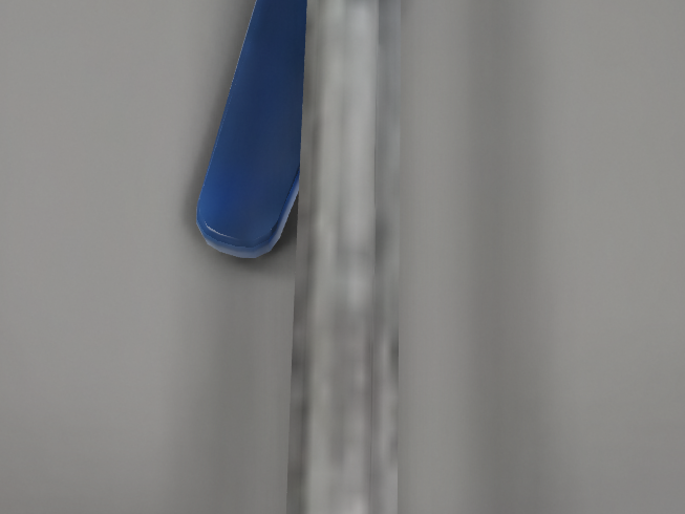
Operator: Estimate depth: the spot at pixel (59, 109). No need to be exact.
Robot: 6 in
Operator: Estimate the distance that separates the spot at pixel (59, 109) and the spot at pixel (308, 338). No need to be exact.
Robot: 3 in
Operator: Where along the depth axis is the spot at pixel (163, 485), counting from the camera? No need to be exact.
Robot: 5 in
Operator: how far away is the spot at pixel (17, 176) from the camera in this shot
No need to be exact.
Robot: 6 in
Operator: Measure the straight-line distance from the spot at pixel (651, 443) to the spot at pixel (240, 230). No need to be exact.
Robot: 3 in
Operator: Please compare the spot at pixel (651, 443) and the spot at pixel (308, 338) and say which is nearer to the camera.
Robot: the spot at pixel (308, 338)
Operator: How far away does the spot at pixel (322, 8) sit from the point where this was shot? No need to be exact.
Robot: 5 in
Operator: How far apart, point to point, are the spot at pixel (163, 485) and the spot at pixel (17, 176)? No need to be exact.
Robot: 2 in
